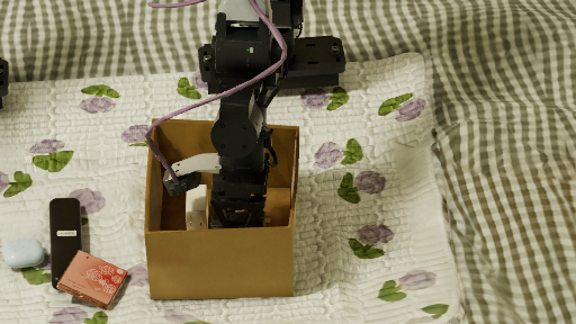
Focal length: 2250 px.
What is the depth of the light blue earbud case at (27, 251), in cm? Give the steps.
Actual span ≈ 5.1 cm
Edge pixels: (3, 255), (43, 250)
Span in pixels = √((43 - 3)² + (255 - 250)²) = 40 px
Depth = focal length · actual span / span in pixels = 2250 · 5.1 / 40 = 286.9 cm
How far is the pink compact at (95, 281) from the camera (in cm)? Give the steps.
Actual span ≈ 7.1 cm
Edge pixels: (66, 268), (118, 291)
Span in pixels = √((118 - 66)² + (291 - 268)²) = 57 px
Depth = focal length · actual span / span in pixels = 2250 · 7.1 / 57 = 280.3 cm
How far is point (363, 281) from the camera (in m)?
2.84
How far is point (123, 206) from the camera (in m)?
2.96
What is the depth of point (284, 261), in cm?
278.4
